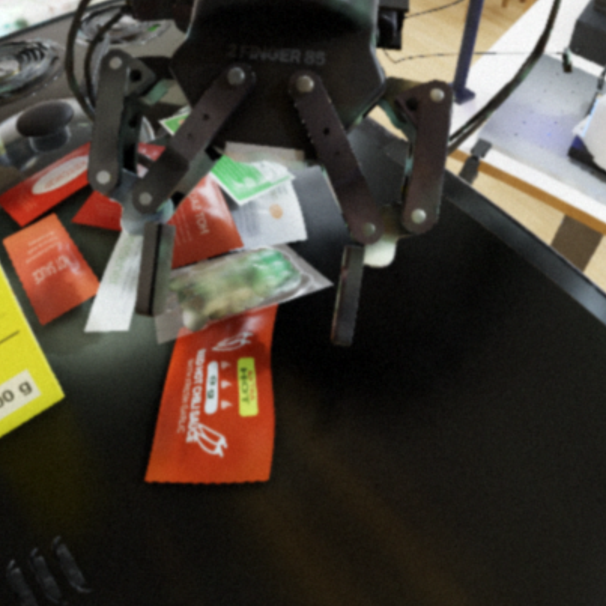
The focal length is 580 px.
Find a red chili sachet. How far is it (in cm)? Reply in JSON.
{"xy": [236, 442], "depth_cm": 21.8}
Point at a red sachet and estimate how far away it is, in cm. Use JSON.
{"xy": [50, 259], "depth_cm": 28.7}
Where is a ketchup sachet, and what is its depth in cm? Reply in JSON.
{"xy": [50, 191], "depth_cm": 32.6}
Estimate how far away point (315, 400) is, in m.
0.236
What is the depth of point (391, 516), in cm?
19.9
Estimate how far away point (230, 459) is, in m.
0.214
